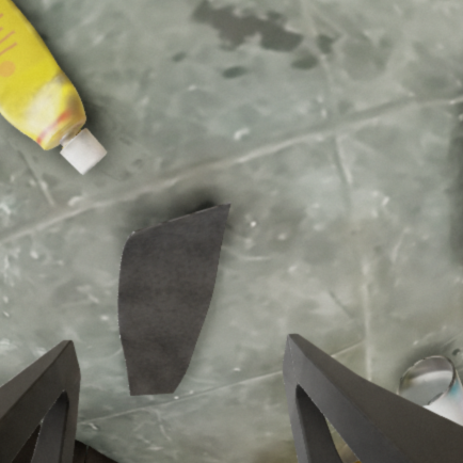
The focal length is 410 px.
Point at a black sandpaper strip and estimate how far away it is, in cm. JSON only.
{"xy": [152, 261], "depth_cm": 16.7}
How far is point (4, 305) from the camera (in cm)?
17.6
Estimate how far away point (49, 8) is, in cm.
11.8
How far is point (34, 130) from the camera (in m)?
0.128
